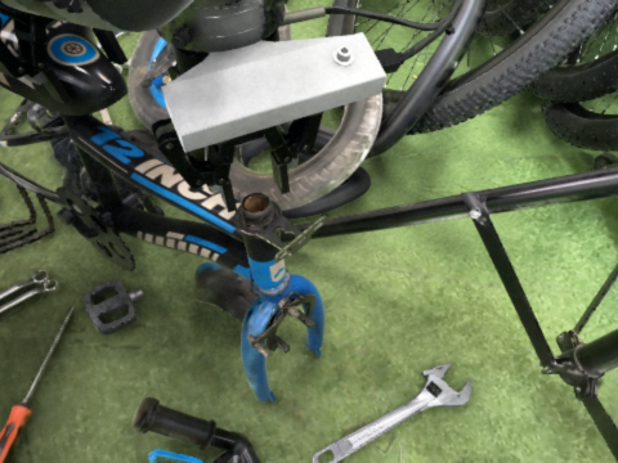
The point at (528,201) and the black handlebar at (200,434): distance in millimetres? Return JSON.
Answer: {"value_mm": 467}
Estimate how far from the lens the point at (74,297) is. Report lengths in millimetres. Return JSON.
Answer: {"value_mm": 841}
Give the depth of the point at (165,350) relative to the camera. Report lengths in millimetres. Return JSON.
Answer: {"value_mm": 810}
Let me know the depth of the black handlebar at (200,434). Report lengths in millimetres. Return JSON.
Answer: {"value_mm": 681}
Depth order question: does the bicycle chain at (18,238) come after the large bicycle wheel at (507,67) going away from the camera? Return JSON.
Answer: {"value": true}
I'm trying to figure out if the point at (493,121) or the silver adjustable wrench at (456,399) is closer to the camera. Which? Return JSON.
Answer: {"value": "silver adjustable wrench at (456,399)"}
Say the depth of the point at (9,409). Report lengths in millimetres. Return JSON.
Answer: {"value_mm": 750}
